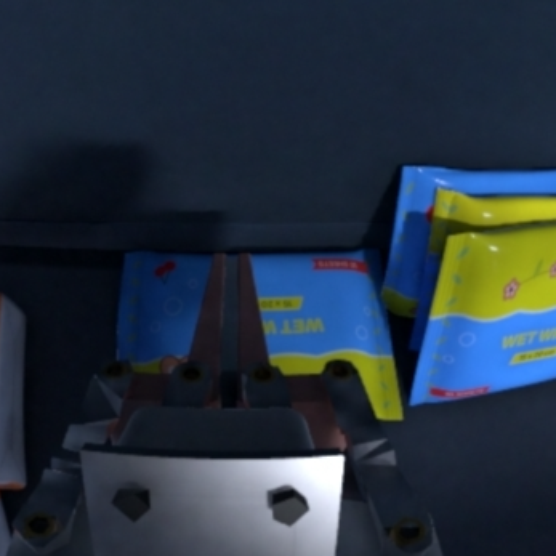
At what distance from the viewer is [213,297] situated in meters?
0.152

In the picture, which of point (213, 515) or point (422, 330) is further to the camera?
point (422, 330)

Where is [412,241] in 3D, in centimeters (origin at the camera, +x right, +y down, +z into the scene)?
(5.8, -1.4, 20.8)

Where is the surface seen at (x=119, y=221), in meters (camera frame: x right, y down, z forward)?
(-0.075, -0.025, 0.223)

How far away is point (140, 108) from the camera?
154 millimetres

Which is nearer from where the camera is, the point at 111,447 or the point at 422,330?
the point at 111,447

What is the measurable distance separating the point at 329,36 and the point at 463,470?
0.637 ft

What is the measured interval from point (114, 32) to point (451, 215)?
0.143 metres

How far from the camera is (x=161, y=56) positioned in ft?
0.438

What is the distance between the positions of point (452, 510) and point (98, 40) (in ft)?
0.771

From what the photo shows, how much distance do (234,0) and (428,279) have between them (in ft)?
0.469

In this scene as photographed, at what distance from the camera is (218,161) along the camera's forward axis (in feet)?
0.600

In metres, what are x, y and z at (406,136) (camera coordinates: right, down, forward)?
(0.048, -0.051, 0.174)

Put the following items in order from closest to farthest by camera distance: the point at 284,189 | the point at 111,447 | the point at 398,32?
the point at 111,447 < the point at 398,32 < the point at 284,189

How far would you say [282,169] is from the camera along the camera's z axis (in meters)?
0.189

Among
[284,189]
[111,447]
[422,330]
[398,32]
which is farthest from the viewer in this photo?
[422,330]

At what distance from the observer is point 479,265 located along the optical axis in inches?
7.12

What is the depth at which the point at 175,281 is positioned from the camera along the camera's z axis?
22.9cm

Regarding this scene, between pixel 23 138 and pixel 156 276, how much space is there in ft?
0.304

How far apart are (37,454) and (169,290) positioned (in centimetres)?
10.2

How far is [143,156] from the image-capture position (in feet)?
0.584

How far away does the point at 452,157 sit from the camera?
7.36 inches
